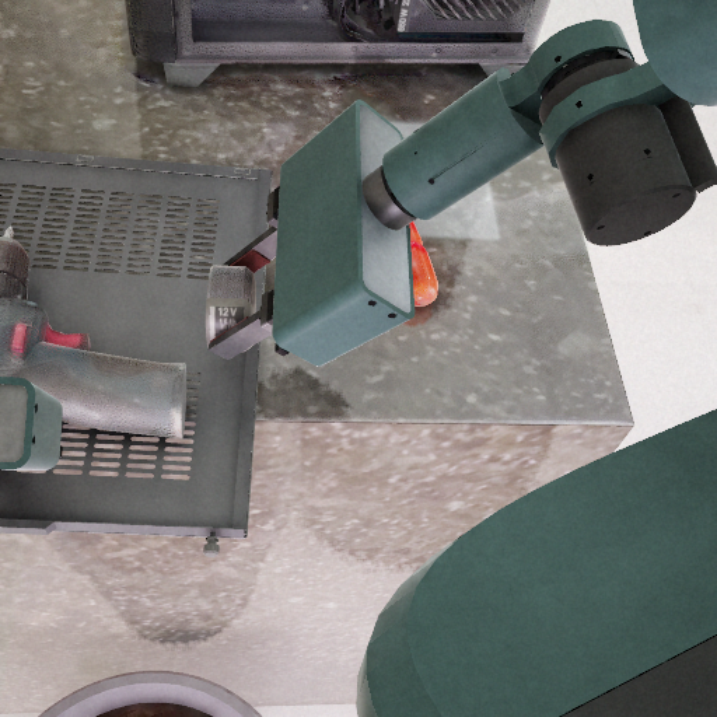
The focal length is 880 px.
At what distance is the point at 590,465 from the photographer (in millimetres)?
301

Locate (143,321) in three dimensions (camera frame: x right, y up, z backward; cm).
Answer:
(-16.5, 2.8, -67.2)

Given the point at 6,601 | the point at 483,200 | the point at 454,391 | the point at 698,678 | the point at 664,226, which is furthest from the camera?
the point at 6,601

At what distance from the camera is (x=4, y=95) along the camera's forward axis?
79.3cm

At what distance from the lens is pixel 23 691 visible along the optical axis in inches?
48.73

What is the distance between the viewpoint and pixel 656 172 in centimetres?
39.2

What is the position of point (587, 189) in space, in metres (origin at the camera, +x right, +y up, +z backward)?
(0.106, 0.078, -0.407)

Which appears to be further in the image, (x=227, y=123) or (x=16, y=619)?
(x=16, y=619)

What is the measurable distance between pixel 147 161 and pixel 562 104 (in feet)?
1.48

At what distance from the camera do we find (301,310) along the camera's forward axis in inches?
19.60

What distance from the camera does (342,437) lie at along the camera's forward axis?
0.67 metres

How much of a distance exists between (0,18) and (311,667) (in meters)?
0.88

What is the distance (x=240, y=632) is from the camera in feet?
3.48

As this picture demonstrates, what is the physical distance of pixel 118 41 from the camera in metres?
0.85

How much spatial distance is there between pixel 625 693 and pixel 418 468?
1.628ft

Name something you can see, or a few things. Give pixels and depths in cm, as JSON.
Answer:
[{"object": "dark grey side panel", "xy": [161, 315], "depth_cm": 67.7}]

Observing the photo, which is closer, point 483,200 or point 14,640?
point 483,200

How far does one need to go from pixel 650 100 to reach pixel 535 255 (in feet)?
1.17
